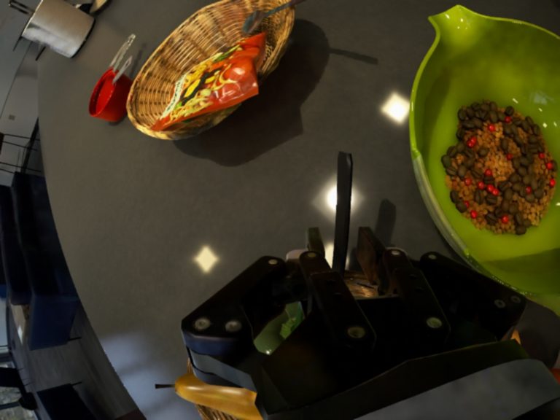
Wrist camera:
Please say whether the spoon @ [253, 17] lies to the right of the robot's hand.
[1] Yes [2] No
[2]
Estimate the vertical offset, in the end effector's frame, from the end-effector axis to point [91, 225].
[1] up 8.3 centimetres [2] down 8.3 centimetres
[2]
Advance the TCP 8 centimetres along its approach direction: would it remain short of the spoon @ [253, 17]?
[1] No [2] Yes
[2]
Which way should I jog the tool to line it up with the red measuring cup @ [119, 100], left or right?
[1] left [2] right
[1]
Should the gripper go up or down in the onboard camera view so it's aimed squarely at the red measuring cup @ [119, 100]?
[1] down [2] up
[2]
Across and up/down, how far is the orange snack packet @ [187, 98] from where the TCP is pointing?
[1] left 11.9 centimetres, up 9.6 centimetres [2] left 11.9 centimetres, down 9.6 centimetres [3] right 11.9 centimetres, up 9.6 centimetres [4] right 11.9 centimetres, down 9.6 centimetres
[1]
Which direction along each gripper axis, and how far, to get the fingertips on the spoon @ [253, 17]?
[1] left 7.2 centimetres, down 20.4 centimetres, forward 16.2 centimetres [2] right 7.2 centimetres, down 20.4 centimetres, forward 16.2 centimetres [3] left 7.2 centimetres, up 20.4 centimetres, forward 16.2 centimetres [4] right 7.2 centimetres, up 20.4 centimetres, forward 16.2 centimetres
[3]
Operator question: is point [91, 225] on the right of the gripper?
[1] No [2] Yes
[1]
